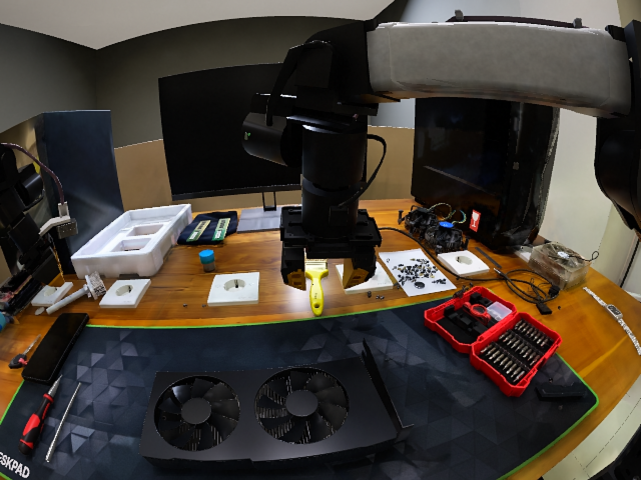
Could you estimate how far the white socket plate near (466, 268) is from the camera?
About 19.4 inches

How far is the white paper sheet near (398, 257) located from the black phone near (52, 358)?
About 25.7 inches

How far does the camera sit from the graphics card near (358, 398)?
About 9.0 inches

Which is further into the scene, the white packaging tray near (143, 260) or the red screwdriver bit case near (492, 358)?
The white packaging tray

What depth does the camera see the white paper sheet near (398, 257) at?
About 22.1 inches

